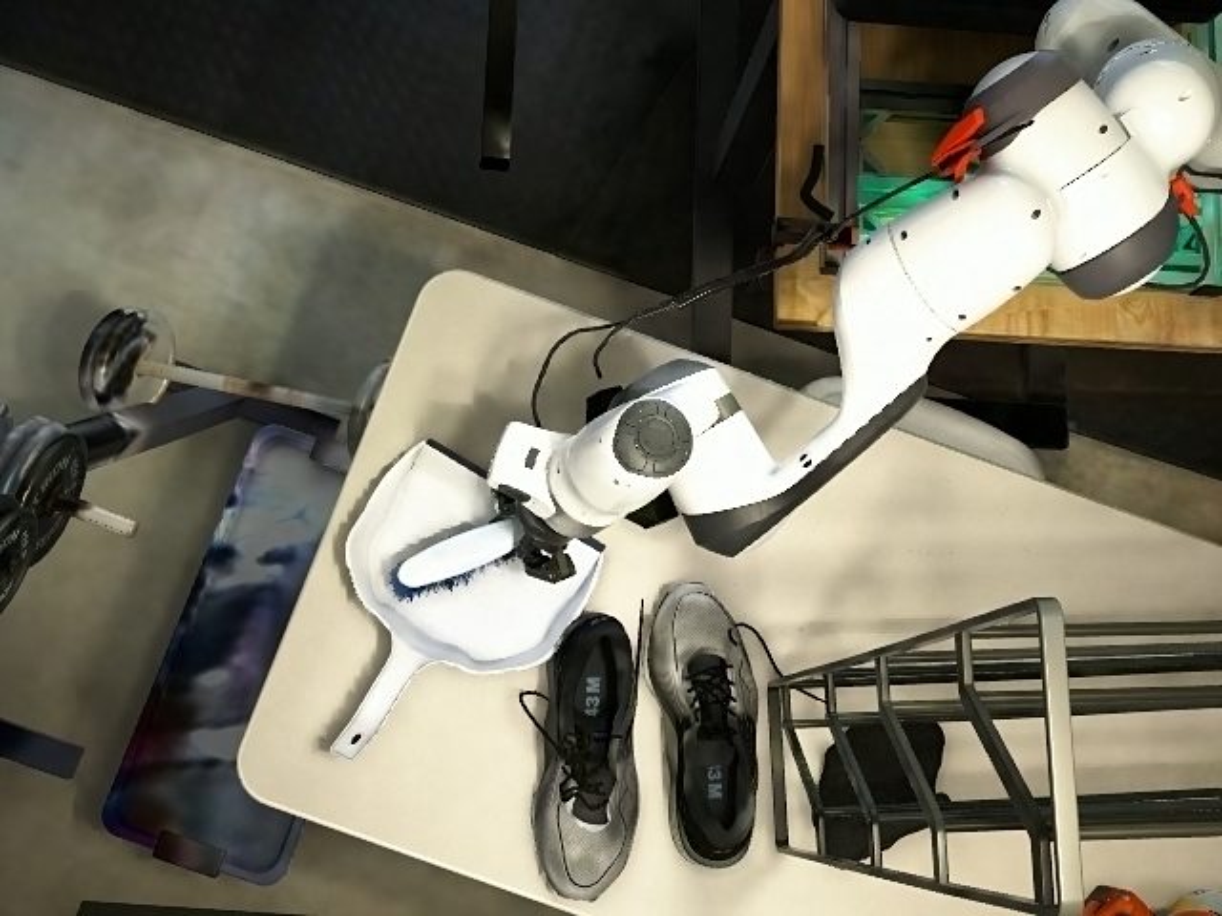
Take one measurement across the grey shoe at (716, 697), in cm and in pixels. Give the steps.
Real span ≈ 28.1 cm
Edges: (697, 582), (743, 856)
Apparent span = √((743 − 697)² + (856 − 582)²) = 278 px
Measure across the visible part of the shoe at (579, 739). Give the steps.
Real span ≈ 28.3 cm
Edges: (577, 616), (582, 900)
Apparent span = √((582 − 577)² + (900 − 616)²) = 284 px
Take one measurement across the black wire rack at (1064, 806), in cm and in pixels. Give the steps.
Real span ≈ 17.9 cm
Edges: (994, 610), (994, 906)
Apparent span = 906 − 610 = 296 px
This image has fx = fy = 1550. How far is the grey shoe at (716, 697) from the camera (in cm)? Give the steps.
Distance from the camera = focal length × real span ÷ apparent span = 1550 × 28.1 ÷ 278 = 156.7 cm
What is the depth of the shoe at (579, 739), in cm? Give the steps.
Distance from the camera = focal length × real span ÷ apparent span = 1550 × 28.3 ÷ 284 = 154.5 cm
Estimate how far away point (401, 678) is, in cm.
156.8
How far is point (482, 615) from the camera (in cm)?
163.7
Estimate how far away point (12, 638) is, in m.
2.426
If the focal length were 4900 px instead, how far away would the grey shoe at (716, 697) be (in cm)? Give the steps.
Distance from the camera = focal length × real span ÷ apparent span = 4900 × 28.1 ÷ 278 = 495.3 cm
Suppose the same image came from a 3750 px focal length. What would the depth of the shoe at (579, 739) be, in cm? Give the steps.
Distance from the camera = focal length × real span ÷ apparent span = 3750 × 28.3 ÷ 284 = 373.7 cm
